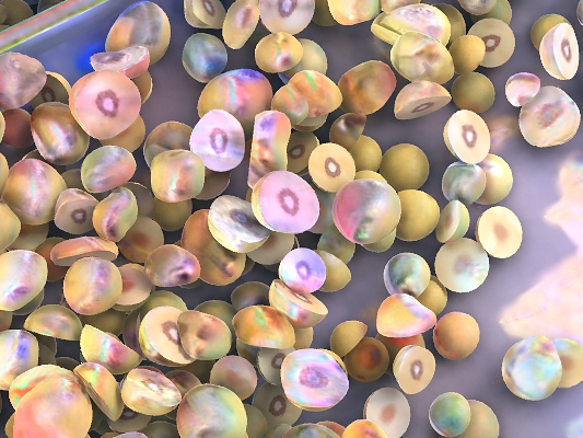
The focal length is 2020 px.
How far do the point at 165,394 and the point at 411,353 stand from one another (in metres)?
0.24

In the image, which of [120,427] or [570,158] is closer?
[120,427]

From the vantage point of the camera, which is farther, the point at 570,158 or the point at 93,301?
the point at 570,158

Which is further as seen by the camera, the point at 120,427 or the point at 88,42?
the point at 88,42

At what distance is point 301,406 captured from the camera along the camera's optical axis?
1878mm

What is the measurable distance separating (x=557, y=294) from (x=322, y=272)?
24.2 centimetres

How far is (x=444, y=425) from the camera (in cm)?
191.3

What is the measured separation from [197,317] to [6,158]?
281 mm

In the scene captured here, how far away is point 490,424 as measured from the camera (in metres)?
1.93

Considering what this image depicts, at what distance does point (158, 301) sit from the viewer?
1926mm

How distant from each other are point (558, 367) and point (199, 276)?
355mm

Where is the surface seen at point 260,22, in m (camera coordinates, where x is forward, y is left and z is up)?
(2.067, 0.031, 0.201)

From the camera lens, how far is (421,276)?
1.95 m

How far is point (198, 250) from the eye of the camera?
1943 mm

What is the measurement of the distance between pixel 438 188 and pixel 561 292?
16.1 centimetres

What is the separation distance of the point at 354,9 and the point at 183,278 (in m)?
0.32

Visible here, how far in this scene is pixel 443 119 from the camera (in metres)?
2.04

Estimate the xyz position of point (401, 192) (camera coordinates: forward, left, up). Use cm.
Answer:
(197.6, -10.8, 2.6)

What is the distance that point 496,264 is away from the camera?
2003 mm

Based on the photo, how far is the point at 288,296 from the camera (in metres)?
1.90

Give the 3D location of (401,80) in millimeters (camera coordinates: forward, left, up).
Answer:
(2054, -112, 141)
